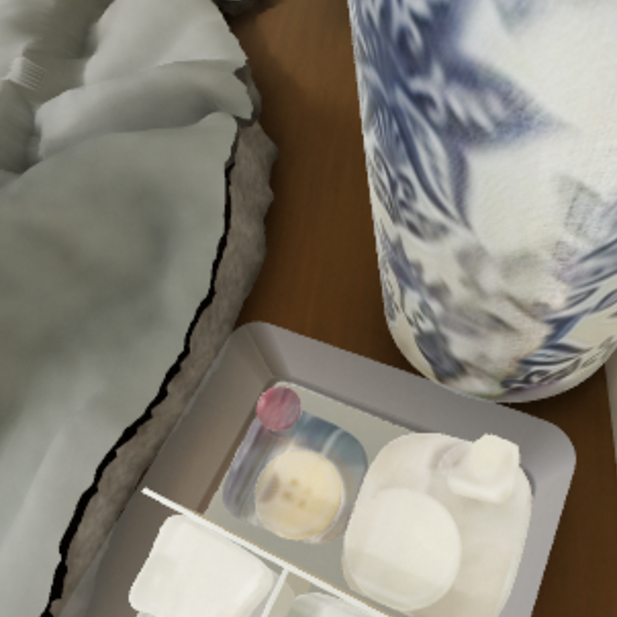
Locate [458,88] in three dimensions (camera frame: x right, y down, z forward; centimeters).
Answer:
(2.0, -2.7, 6.8)

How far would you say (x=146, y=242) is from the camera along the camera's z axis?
18.5 cm

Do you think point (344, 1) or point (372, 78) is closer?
point (372, 78)

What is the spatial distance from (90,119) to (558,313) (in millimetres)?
186

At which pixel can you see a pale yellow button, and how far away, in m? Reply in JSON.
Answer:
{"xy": [307, 505], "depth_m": 0.128}

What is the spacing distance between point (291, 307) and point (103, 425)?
0.245 ft

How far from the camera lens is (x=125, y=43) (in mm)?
255

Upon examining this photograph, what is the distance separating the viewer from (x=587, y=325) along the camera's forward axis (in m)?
0.102

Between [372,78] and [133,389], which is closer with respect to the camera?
[372,78]

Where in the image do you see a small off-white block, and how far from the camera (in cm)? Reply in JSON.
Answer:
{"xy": [497, 477], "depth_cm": 11.2}

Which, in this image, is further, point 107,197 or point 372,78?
point 107,197

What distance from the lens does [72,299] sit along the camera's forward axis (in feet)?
0.603

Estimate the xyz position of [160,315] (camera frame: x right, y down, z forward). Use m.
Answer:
(-0.049, 0.006, 0.165)

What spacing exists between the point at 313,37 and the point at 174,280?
0.559ft

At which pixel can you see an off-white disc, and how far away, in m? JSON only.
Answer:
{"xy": [409, 556], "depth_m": 0.107}

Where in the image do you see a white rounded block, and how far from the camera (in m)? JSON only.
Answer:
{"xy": [213, 587], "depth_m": 0.106}

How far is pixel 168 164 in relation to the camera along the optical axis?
0.176 m

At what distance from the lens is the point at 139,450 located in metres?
0.151

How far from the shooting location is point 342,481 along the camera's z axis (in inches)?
5.16

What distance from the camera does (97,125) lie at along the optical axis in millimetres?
205

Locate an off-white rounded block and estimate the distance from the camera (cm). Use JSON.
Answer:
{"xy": [479, 601], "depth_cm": 10.1}

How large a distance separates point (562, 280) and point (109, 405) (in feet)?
0.408
